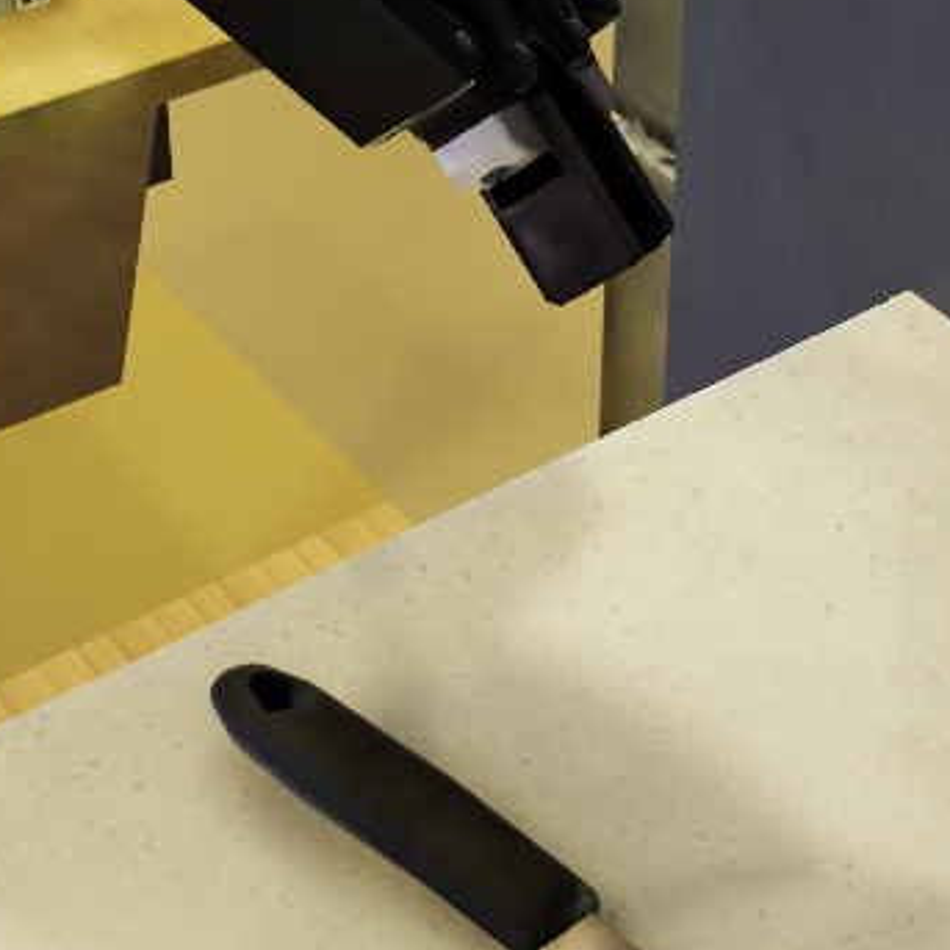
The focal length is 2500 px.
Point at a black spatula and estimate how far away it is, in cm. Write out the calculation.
Position in the image: (430, 801)
Edge pixels: (407, 874), (468, 789)
Size in the image = √((468 − 407)² + (874 − 789)²) = 105 px
Physical size ≈ 2.7 cm
Distance = focal length × physical size / size in the image = 2500 × 2.7 / 105 = 64.3 cm
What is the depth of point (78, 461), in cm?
211.8
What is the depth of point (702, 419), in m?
0.815
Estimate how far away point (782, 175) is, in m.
0.921
